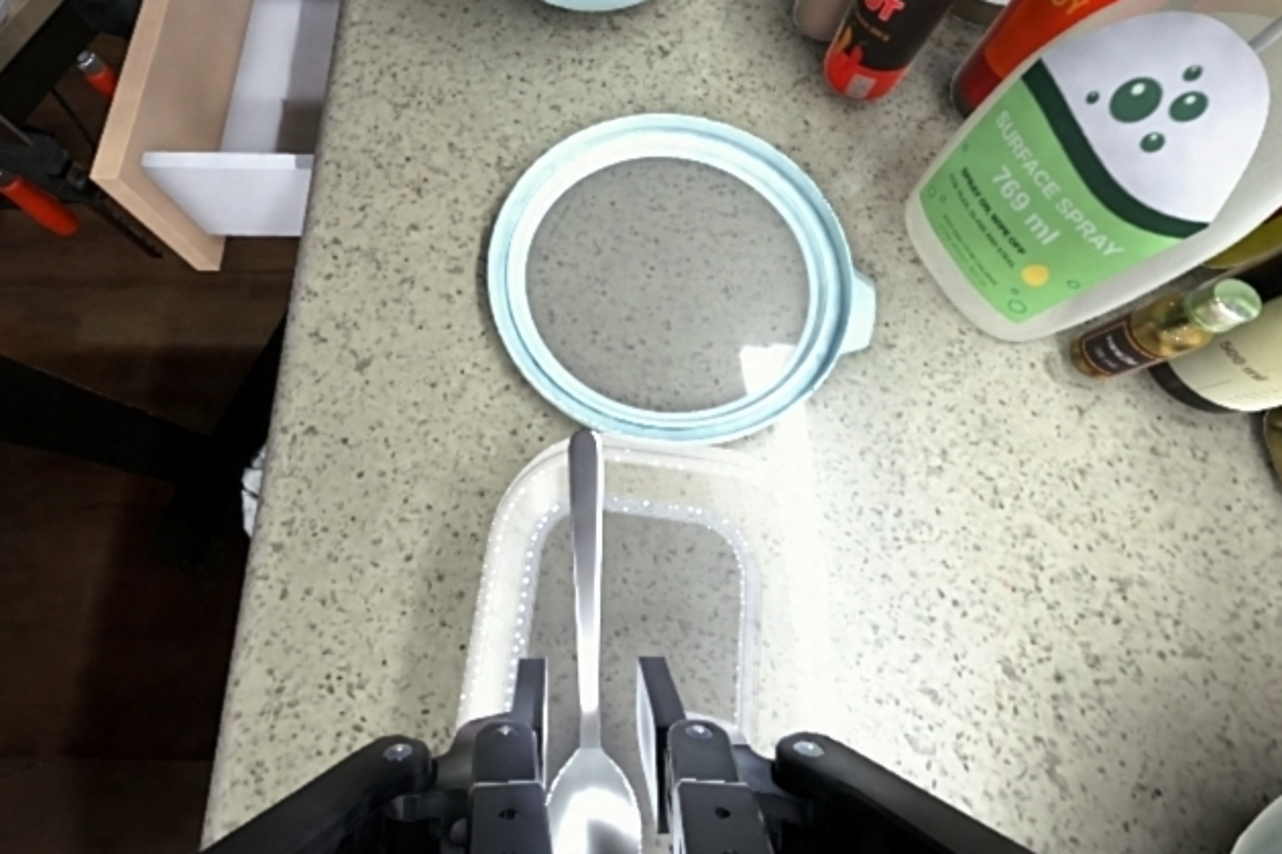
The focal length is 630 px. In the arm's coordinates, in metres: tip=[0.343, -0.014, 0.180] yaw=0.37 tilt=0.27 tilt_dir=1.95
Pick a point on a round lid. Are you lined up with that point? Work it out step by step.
Round lid: pixel (615, 308)
Spot straight below the gripper: (584, 656)
Error right in the image ~ 0.018 m
Error up in the image ~ 0.165 m
Image right, in the arm's axes = (cos(yaw), sin(yaw)) = (cos(0.37), sin(0.37)) = (0.932, 0.362)
Image up, in the arm's axes = (-sin(yaw), cos(yaw)) = (-0.362, 0.932)
Move = error right * image right + error up * image up = 0.018 * (0.932, 0.362) + 0.165 * (-0.362, 0.932) = (-0.043, 0.160) m
Goal = tip + move = (0.343, -0.014) + (-0.043, 0.160) = (0.300, 0.146) m
Length of the move = sqrt((-0.043)**2 + 0.160**2) = 0.166 m
Lined up (within 0.02 m)? 0.166 >= 0.02, so no
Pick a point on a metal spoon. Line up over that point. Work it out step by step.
Metal spoon: pixel (585, 785)
Spot straight below the gripper: (584, 656)
Error right in the image ~ 0.000 m
Error up in the image ~ -0.052 m
Image right, in the arm's axes = (cos(yaw), sin(yaw)) = (cos(0.37), sin(0.37)) = (0.932, 0.362)
Image up, in the arm's axes = (-sin(yaw), cos(yaw)) = (-0.362, 0.932)
Move = error right * image right + error up * image up = 0.000 * (0.932, 0.362) + (-0.052) * (-0.362, 0.932) = (0.019, -0.048) m
Goal = tip + move = (0.343, -0.014) + (0.019, -0.048) = (0.362, -0.062) m
Length of the move = sqrt(0.019**2 + (-0.048)**2) = 0.052 m
Lined up already (within 0.02 m)? 0.052 >= 0.02, so no
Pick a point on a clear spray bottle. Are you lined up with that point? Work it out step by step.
Clear spray bottle: pixel (1236, 76)
Spot straight below the gripper: (584, 656)
Error right in the image ~ 0.201 m
Error up in the image ~ 0.179 m
Image right, in the arm's axes = (cos(yaw), sin(yaw)) = (cos(0.37), sin(0.37)) = (0.932, 0.362)
Image up, in the arm's axes = (-sin(yaw), cos(yaw)) = (-0.362, 0.932)
Move = error right * image right + error up * image up = 0.201 * (0.932, 0.362) + 0.179 * (-0.362, 0.932) = (0.123, 0.240) m
Goal = tip + move = (0.343, -0.014) + (0.123, 0.240) = (0.466, 0.226) m
Length of the move = sqrt(0.123**2 + 0.240**2) = 0.270 m
Lined up (within 0.02 m)? 0.270 >= 0.02, so no
